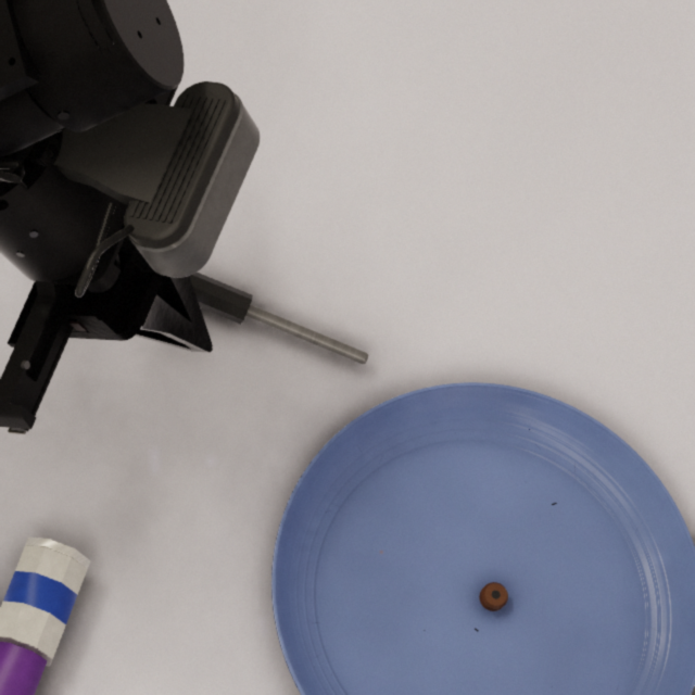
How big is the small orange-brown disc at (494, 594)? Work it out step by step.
Physical size: about 1.3 cm
Edge pixels: (483, 606), (504, 586)
Size in the image = sqrt((504 - 483)^2 + (606 - 586)^2) = 29 px
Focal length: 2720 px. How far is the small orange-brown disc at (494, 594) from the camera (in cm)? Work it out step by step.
Distance = focal length * physical size / size in the image = 2720 * 1.3 / 29 = 121.9 cm
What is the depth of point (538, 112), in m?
1.292
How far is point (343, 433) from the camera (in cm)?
119.2
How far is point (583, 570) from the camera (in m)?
1.210
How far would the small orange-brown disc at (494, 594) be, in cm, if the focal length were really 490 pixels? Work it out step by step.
Distance = focal length * physical size / size in the image = 490 * 1.3 / 29 = 22.0 cm
